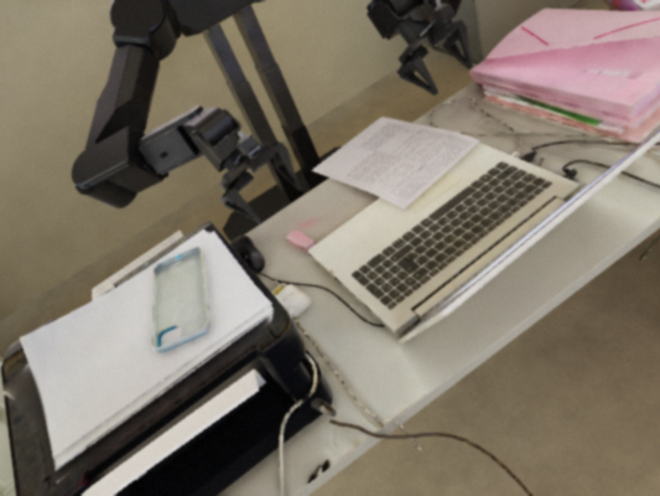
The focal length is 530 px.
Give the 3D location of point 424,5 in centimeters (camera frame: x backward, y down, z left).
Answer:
(-100.5, -45.4, -17.6)

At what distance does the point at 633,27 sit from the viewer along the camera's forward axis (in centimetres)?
87.6

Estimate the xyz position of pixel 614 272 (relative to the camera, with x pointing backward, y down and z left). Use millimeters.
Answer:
(-1589, 70, -829)

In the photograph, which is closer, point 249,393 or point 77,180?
point 249,393

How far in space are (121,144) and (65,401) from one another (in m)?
0.53

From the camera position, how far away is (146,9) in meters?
1.12

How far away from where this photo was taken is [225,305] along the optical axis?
67.1 cm

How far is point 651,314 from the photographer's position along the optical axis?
1466 millimetres

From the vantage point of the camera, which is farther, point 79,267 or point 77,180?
point 79,267

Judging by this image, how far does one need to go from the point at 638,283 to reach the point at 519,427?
553 millimetres

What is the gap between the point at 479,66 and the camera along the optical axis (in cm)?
109.6

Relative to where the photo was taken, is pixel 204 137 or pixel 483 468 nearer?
pixel 204 137

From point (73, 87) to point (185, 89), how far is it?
46.0 cm

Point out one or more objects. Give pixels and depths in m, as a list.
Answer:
- open laptop (373, 258): 0.885 m
- grey phone case (177, 272): 0.746 m
- pink elastic folder (614, 66): 0.946 m
- white printed pages (393, 160): 1.055 m

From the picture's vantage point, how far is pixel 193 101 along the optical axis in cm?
239.2

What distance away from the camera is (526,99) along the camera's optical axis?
102.2 cm

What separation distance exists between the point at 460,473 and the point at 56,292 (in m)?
2.01

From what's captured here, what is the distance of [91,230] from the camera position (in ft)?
8.05
